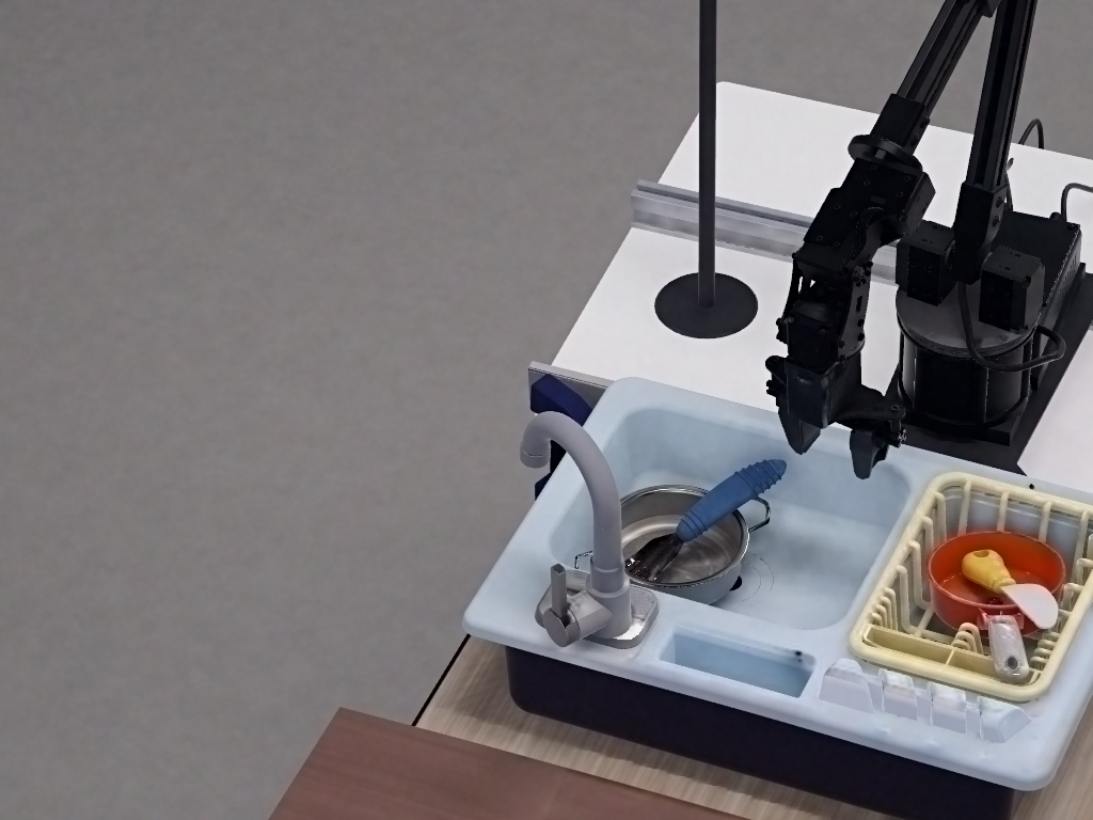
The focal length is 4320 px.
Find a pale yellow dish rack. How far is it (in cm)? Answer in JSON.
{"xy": [897, 647], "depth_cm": 274.9}
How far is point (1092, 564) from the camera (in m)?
2.784
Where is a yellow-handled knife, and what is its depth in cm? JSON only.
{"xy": [981, 572], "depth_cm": 281.4}
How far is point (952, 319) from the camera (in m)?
2.929
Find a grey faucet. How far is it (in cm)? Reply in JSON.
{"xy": [607, 612], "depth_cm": 272.5}
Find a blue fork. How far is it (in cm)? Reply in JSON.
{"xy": [729, 499], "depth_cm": 287.2}
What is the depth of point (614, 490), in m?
2.677
